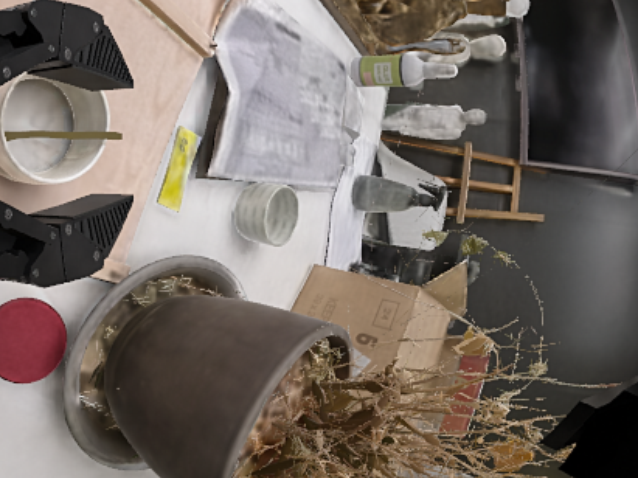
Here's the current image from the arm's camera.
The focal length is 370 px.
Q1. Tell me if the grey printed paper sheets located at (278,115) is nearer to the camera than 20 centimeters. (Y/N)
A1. N

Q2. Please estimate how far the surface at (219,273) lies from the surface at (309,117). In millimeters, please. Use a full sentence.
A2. The direct distance between the surface at (219,273) and the surface at (309,117) works out to 317 millimeters.

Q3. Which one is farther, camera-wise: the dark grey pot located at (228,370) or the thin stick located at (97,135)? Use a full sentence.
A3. Comparing the thin stick located at (97,135) and the dark grey pot located at (228,370), the more distant object is the dark grey pot.

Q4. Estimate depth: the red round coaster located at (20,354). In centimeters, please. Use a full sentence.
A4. The camera is separated from the red round coaster located at (20,354) by 24.1 centimeters.

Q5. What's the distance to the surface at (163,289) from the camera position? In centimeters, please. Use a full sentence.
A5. From where the picture was taken, the surface at (163,289) is about 38.7 centimeters away.

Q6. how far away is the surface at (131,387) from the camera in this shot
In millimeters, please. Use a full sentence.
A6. The surface at (131,387) sits 274 millimeters from the camera.

